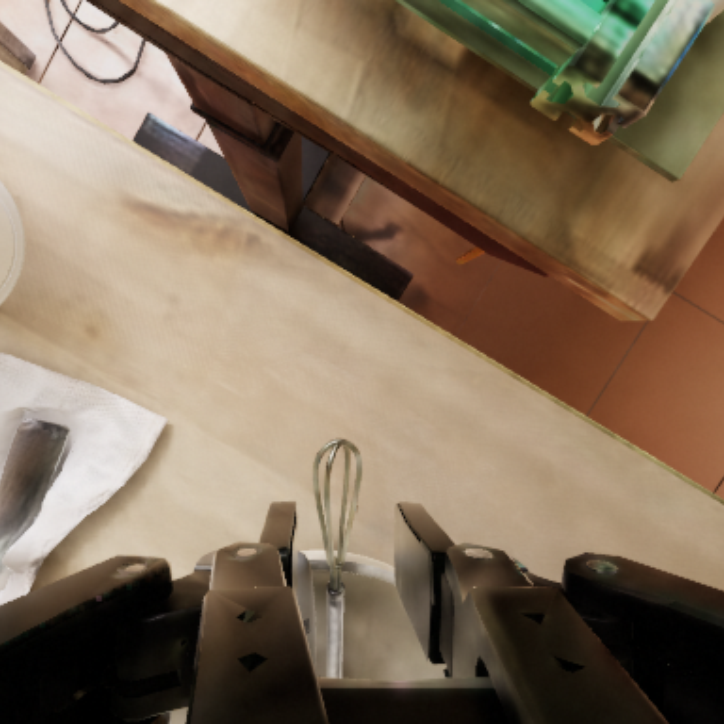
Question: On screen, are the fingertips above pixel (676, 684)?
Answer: Yes.

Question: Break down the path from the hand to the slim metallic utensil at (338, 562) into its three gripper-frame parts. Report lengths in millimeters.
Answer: 0 millimeters to the left, 17 millimeters down and 31 millimeters forward in the hand's frame.

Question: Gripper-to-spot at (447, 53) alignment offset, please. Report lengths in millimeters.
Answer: Move 60 millimeters to the right and 207 millimeters up.

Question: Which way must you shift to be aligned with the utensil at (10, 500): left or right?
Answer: Looks like left.

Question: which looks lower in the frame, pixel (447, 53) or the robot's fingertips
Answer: The robot's fingertips are lower in the frame.

